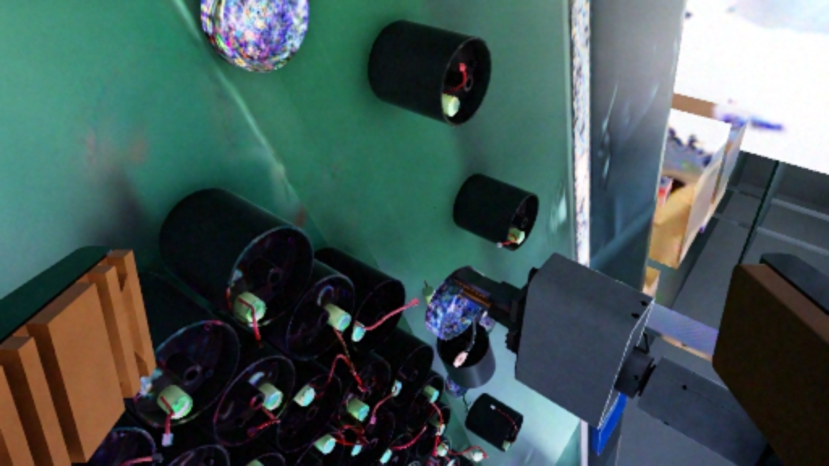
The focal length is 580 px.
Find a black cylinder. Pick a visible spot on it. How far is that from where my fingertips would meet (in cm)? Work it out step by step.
Where the fingertips would meet: at (431, 310), depth ≈ 7.0 cm
Black cylinder: at (501, 429), depth ≈ 102.6 cm
Forward = object depth - fingertip depth = 102.6 - 7.0 = 95.6 cm
Right of the fingertips ≈ 15.0 cm
Down from the fingertips ≈ 33.7 cm
Distance = sqrt(forward^2 + right^2 + down^2) = sqrt(95.6^2 + 15.0^2 + 33.7^2) = 102.5 cm
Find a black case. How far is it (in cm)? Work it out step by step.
Position in the image: (319, 322)
Edges: (299, 360), (352, 284)
Size in pixels = sqrt((352 - 299)^2 + (360 - 284)^2) = 93 px
True size ≈ 7.4 cm
Depth = focal length * true size / size in pixels = 580 * 7.4 / 93 = 46.2 cm
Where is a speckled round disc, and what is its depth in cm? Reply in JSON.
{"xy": [447, 300], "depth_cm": 53.2}
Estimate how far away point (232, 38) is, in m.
0.378
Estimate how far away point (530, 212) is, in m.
0.738
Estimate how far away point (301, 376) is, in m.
0.482
